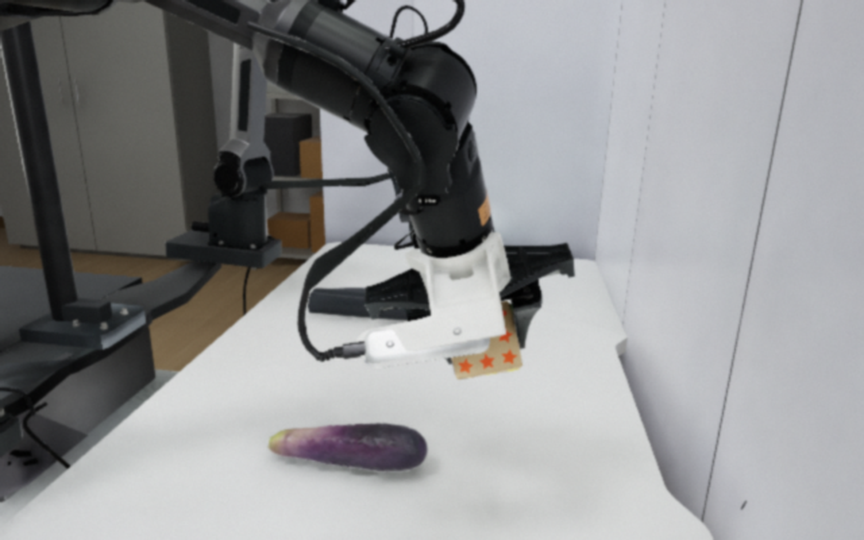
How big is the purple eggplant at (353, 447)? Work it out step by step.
True span ≈ 16.0 cm
Edges: (266, 447), (427, 447)
Apparent span = 427 - 266 = 161 px
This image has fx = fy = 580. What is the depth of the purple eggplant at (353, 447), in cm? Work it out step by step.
Distance = focal length * true span / apparent span = 580 * 16.0 / 161 = 57.6 cm
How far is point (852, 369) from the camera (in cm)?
33.2
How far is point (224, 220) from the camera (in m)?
1.02
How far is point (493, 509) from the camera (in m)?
0.53
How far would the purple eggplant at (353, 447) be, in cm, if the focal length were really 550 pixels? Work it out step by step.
Distance = focal length * true span / apparent span = 550 * 16.0 / 161 = 54.7 cm
